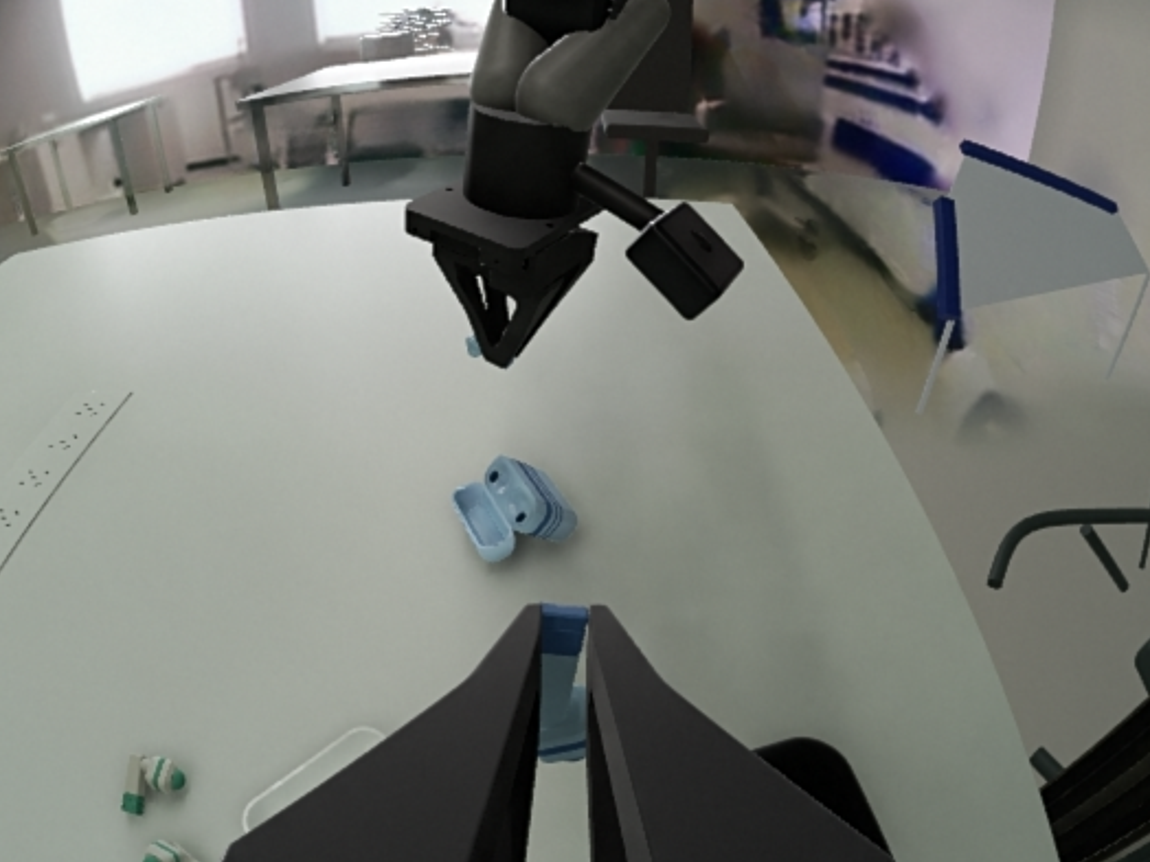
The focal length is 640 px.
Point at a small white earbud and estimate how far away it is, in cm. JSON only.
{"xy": [176, 858], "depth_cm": 17.9}
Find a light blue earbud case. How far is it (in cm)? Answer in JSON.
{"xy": [490, 523], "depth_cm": 32.8}
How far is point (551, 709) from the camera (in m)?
0.111
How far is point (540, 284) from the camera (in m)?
0.281
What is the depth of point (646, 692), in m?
0.071
